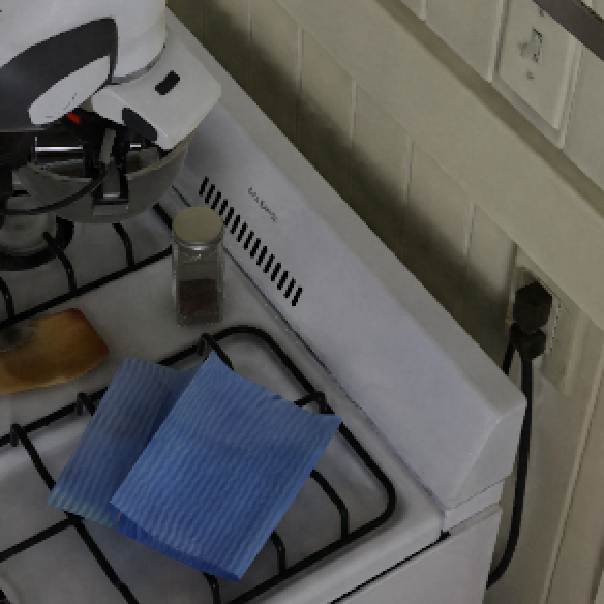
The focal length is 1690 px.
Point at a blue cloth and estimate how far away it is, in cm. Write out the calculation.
Location: (214, 505)
Edges: (149, 545), (238, 374)
Apparent size = sqrt((238 - 149)**2 + (545 - 374)**2) = 193 px
Physical size ~ 15.3 cm
Depth = focal length * physical size / apparent size = 1690 * 15.3 / 193 = 134.0 cm
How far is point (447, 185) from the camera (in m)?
1.385
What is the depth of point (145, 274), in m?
1.478
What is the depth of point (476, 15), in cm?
124.8
